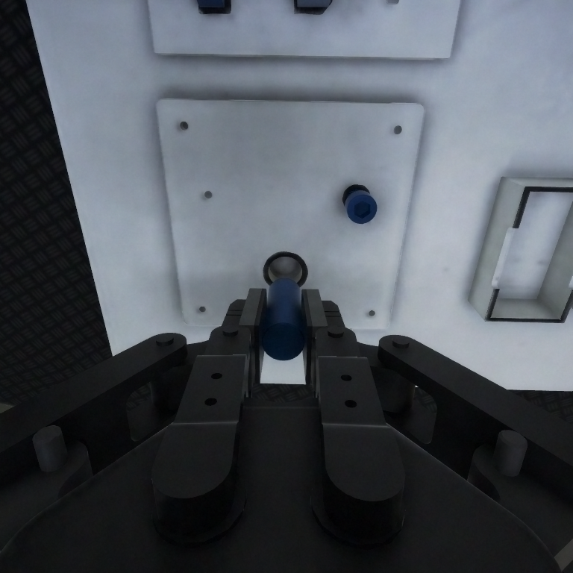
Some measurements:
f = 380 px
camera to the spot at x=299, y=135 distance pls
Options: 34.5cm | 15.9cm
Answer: 15.9cm
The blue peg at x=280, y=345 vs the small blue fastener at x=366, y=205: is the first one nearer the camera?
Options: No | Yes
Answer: Yes
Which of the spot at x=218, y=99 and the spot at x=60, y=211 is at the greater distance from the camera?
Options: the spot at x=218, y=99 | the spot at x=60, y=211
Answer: the spot at x=60, y=211
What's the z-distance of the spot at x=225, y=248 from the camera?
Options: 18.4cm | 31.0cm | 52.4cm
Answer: 18.4cm
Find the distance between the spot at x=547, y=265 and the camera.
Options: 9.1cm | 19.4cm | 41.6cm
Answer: 19.4cm
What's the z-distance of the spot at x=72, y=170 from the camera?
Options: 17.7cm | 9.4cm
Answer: 17.7cm
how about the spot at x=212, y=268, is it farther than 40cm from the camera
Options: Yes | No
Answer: No
